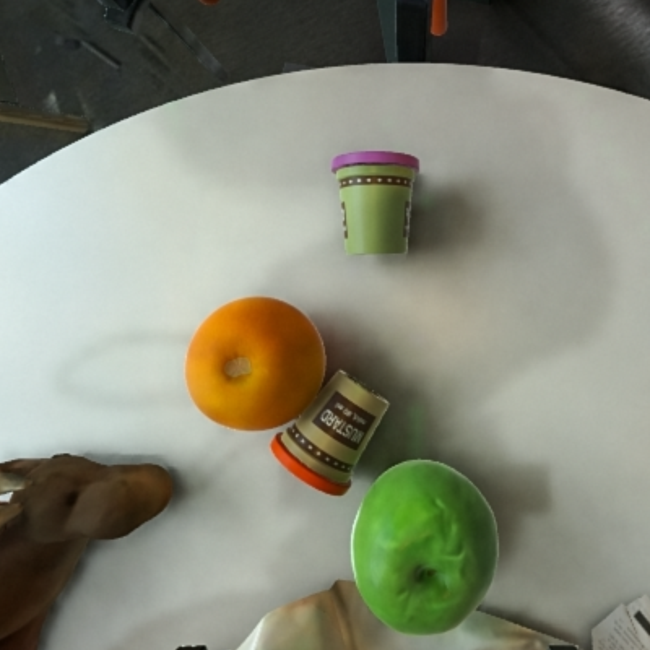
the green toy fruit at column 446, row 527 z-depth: 19.7 cm
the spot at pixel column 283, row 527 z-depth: 28.9 cm
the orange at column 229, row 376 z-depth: 23.1 cm
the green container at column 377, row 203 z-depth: 22.6 cm
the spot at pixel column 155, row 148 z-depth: 31.0 cm
